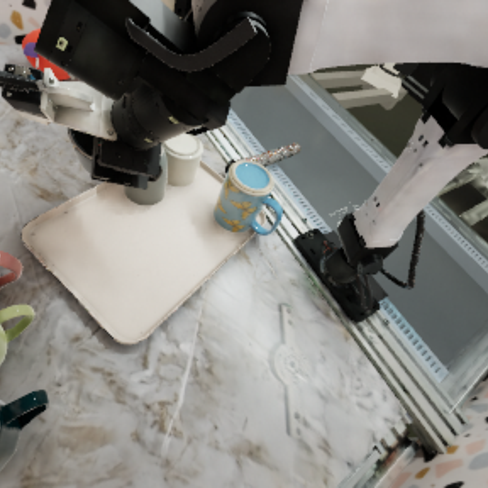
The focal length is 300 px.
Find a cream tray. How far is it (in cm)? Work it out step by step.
Position in the image: (143, 244)
Opposite edges: (98, 184), (196, 289)
Span in the image = √((196 - 98)² + (289 - 184)²) = 144 px
Physical span ≈ 26.9 cm
Distance = focal length · physical span / span in the image = 300 · 26.9 / 144 = 56.0 cm
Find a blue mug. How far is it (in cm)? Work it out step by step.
Position in the image: (256, 182)
Opposite edges: (241, 232), (263, 166)
Span in the image = √((263 - 241)² + (232 - 166)²) = 70 px
Physical span ≈ 13.1 cm
Distance = focal length · physical span / span in the image = 300 · 13.1 / 70 = 56.1 cm
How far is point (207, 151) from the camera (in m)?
0.704
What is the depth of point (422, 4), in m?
0.193
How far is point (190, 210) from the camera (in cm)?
58.7
